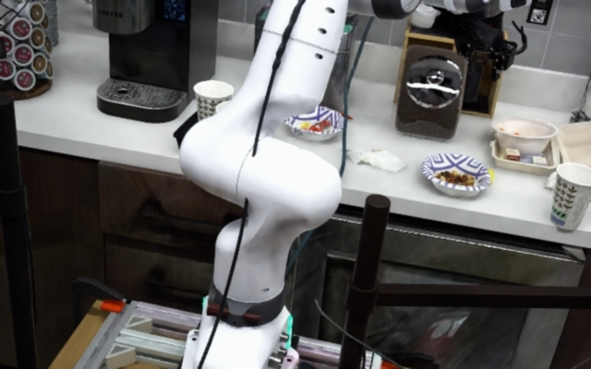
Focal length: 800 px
### Give me the range from the camera to the bowl at (x=442, y=160). [centimetres]
178 cm

### So how far away from us is the coffee pod at (x=25, y=29) in this picture (centimetres)?
181 cm

### distance camera the spot at pixel (x=50, y=191)
[centimetres]
185 cm

### What is the depth value of the spot at pixel (x=27, y=193) (centimetres)?
186 cm

### Quick one: depth of the spot at pixel (x=360, y=206) (centimetres)?
170 cm

### So which is further, the spot at pixel (x=560, y=267) or the spot at pixel (x=372, y=66)?
The spot at pixel (x=372, y=66)

### If I'm looking through this camera, how far away is the spot at pixel (x=164, y=66) (centimetres)?
191 cm

### Let me know the depth of the spot at pixel (x=327, y=91). [centimetres]
196 cm

